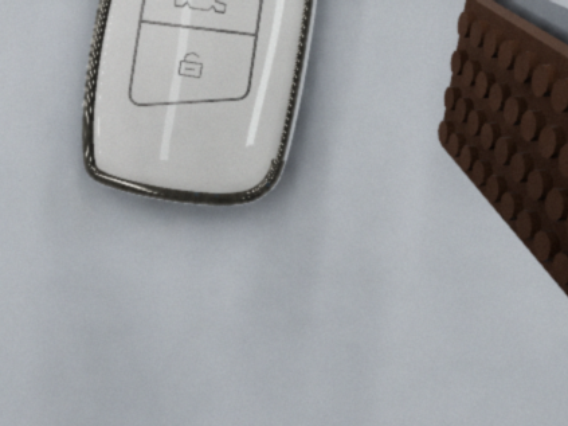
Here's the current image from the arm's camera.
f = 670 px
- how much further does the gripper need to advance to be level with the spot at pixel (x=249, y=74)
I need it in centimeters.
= 2.2
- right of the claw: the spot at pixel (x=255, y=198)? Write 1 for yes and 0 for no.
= 1
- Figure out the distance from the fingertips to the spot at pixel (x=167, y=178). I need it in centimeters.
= 3.6
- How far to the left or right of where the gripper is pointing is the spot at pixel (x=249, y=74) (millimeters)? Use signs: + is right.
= 16
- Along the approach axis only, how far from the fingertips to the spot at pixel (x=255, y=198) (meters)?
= 0.018
